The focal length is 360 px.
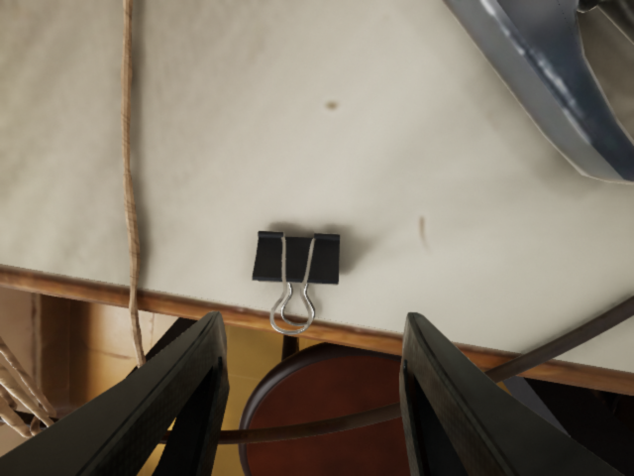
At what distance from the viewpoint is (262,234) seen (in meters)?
0.140

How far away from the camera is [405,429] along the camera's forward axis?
0.295ft

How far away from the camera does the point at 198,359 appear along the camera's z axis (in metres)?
0.080

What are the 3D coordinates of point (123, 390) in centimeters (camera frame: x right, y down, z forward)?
(-3.4, 2.7, 6.4)

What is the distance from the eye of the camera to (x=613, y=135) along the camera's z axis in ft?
0.359

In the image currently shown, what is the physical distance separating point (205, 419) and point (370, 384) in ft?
1.437

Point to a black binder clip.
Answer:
(318, 263)

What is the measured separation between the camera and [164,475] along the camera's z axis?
8.0 centimetres

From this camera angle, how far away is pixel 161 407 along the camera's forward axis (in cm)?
6.4

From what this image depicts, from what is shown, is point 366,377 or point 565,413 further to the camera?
point 366,377

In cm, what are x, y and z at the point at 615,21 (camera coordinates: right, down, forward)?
(9.2, -6.6, 11.1)

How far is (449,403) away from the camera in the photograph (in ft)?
0.207

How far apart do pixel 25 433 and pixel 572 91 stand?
0.833 ft

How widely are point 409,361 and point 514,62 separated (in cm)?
9.6

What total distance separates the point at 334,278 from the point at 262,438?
3.49 inches

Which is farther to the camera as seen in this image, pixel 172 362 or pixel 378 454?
pixel 378 454

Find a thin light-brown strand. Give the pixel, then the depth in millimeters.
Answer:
(125, 80), 130 millimeters

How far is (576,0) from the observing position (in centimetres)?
10.1

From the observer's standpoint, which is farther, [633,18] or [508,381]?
[508,381]
